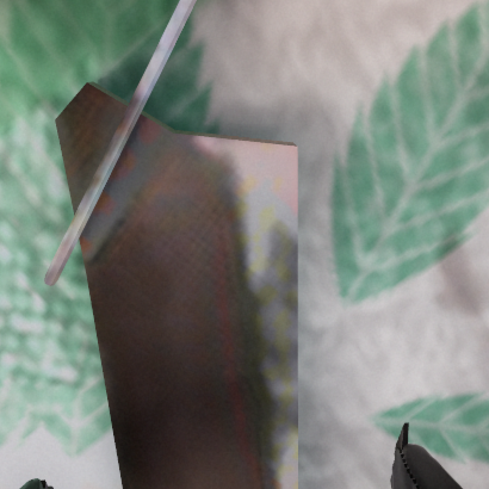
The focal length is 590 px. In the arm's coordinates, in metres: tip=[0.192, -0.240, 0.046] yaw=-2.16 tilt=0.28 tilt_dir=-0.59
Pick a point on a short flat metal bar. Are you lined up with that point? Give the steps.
Short flat metal bar: pixel (191, 217)
Going straight down, the gripper lands at: (224, 455)
Error right in the image ≈ -0.003 m
Error up in the image ≈ 0.045 m
Image right, in the arm's axes = (cos(yaw), sin(yaw)) = (cos(-2.16), sin(-2.16)) = (-0.556, -0.831)
Image up, in the arm's axes = (-sin(yaw), cos(yaw)) = (0.831, -0.556)
Move = error right * image right + error up * image up = -0.003 * (-0.556, -0.831) + 0.045 * (0.831, -0.556) = (0.039, -0.023) m
Goal = tip + move = (0.192, -0.240) + (0.039, -0.023) = (0.231, -0.263) m
Length of the move = sqrt(0.039^2 + (-0.023)^2) = 0.045 m
Lined up (within 0.02 m)? 0.045 >= 0.02, so no
